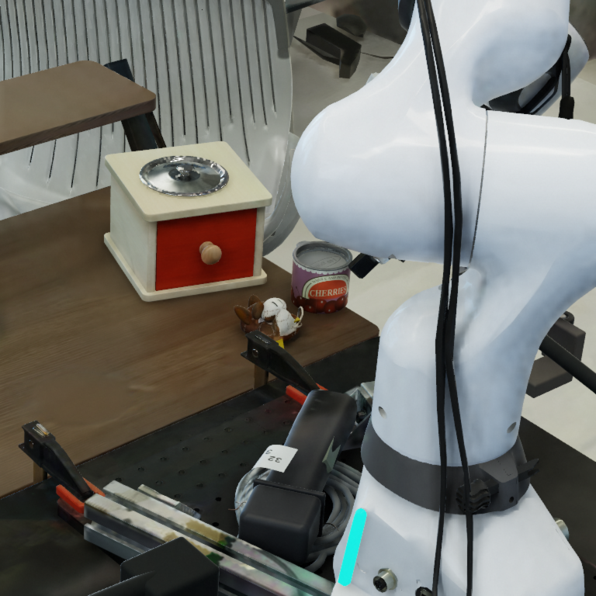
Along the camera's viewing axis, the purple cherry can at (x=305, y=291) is 1.87 meters out.
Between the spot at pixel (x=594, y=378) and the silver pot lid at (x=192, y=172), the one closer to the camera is the spot at pixel (x=594, y=378).
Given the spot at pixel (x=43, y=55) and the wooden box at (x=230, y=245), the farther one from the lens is the spot at pixel (x=43, y=55).
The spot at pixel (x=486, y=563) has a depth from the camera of 1.23 meters.
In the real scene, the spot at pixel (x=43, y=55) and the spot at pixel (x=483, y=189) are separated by 1.36 meters, point to point.
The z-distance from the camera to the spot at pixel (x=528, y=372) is 1.23 meters.
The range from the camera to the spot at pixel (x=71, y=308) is 1.86 meters.
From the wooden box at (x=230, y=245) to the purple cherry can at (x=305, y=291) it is 0.10 meters.
